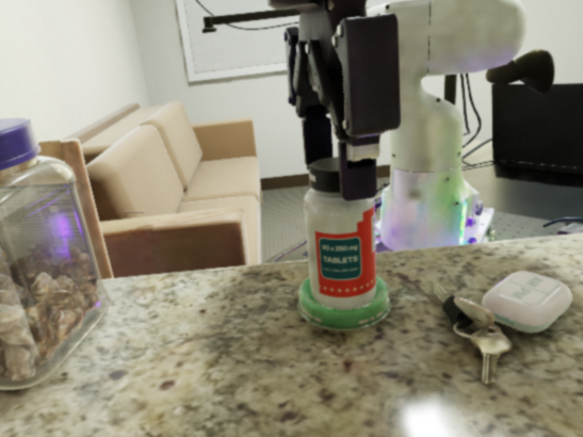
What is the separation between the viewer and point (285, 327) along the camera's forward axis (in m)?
0.356

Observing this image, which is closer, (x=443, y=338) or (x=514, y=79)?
(x=443, y=338)

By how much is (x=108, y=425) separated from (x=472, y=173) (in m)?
1.281

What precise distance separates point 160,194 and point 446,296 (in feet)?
5.202

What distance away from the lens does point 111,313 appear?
0.391m

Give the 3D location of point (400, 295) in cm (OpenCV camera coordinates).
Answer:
(8.8, 6.4, 38.6)

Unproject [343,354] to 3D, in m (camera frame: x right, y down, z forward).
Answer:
(0.035, 0.094, 0.323)

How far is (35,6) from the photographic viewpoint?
176.7cm

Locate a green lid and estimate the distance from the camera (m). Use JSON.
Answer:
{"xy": [375, 316], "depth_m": 0.351}

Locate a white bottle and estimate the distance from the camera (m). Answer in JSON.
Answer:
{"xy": [343, 286], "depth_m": 0.336}

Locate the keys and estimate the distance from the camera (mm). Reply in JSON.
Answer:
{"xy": [492, 350], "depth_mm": 308}

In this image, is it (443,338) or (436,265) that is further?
(436,265)

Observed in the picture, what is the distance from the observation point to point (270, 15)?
4.284 ft

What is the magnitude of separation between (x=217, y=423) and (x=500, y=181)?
3.906ft

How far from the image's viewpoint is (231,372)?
312 millimetres

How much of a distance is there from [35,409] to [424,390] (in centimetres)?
25.0

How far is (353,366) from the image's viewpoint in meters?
0.311

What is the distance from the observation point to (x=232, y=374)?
1.018 feet

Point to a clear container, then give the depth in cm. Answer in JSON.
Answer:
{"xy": [29, 266], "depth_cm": 29.3}

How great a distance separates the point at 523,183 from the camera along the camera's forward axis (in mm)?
1248

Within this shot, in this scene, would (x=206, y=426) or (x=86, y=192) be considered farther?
(x=86, y=192)
